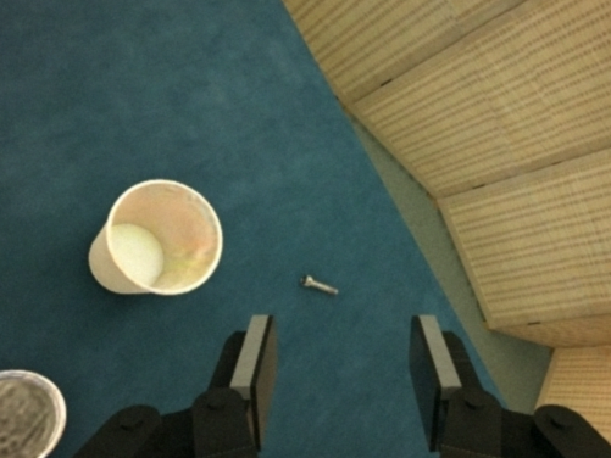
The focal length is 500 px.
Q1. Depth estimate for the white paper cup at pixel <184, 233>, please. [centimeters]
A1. 37.5

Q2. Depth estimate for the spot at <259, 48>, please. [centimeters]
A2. 51.6

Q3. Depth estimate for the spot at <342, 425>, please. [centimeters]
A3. 47.4

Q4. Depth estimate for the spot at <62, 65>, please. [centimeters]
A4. 39.7

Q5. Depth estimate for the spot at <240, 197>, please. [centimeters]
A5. 46.4

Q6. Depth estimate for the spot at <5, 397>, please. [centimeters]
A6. 30.2

